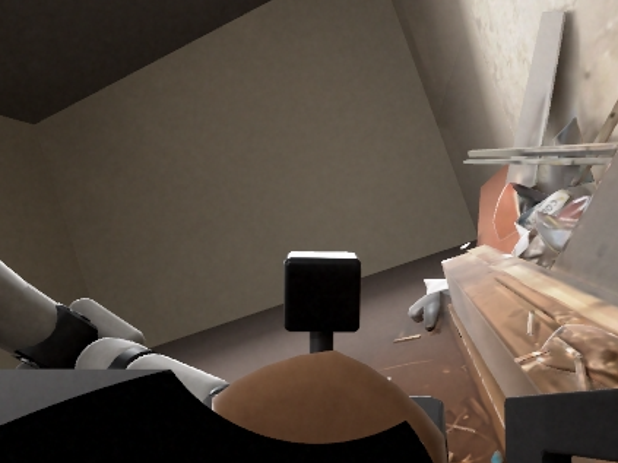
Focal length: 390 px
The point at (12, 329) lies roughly 449 mm from the fingertips.
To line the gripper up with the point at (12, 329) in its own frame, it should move 315 mm left and 34 mm down.
